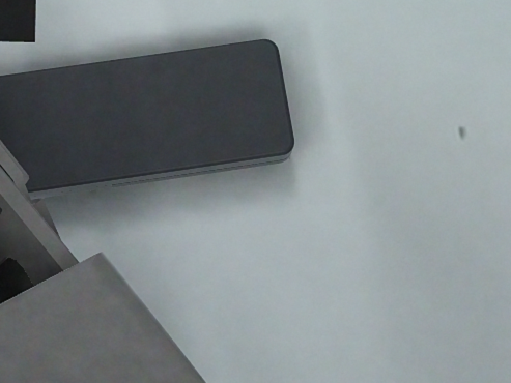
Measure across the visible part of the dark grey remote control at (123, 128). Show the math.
Real size ≈ 3.8 cm
Opposite edges: (113, 60), (131, 182)
Size in pixels = sqrt((131 - 113)^2 + (182 - 60)^2) = 123 px
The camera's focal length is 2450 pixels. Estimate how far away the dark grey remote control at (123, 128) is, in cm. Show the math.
Depth = focal length * real size / size in pixels = 2450 * 3.8 / 123 = 75.7 cm
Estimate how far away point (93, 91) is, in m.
0.754
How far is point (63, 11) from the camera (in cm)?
77.5
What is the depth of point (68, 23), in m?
0.775
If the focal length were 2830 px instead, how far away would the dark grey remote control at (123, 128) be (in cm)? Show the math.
Depth = focal length * real size / size in pixels = 2830 * 3.8 / 123 = 87.4 cm
